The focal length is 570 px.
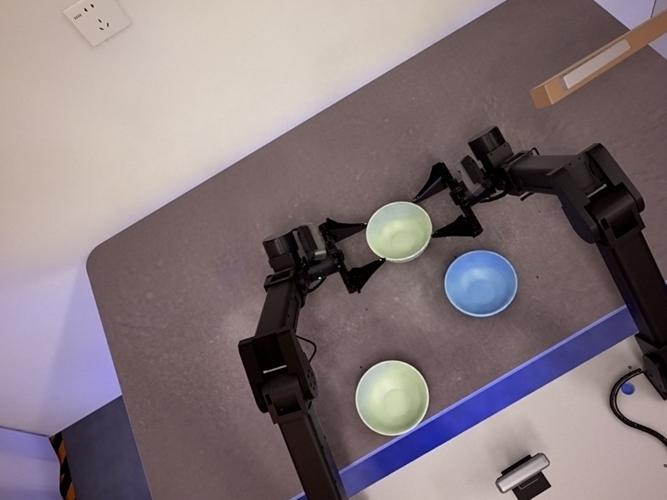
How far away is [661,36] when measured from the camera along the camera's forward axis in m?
1.892

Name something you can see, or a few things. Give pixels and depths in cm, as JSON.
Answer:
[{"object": "green bowl", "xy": [400, 393], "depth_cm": 109.5}, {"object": "blue bowl", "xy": [492, 287], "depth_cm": 113.3}]

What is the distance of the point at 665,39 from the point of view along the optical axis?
1916mm

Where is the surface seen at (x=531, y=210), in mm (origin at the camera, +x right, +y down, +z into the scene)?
(411, -82, 1185)

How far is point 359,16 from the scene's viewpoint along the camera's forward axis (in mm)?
1286

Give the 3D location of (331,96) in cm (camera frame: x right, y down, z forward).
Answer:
(-0.5, -38.4, 143.9)

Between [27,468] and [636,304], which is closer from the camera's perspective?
[636,304]

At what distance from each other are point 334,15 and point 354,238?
0.487 meters

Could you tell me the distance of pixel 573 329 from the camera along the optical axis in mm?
1062

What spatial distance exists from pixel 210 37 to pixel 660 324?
964 millimetres

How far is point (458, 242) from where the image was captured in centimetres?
119.9

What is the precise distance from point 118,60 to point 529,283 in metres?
0.906

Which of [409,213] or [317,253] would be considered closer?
[317,253]

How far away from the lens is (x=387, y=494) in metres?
1.033

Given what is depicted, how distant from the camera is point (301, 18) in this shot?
122.4 cm

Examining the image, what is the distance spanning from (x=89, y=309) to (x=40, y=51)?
843mm

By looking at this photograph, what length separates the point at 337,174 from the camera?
4.460 feet

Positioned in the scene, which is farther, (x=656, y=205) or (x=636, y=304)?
(x=656, y=205)
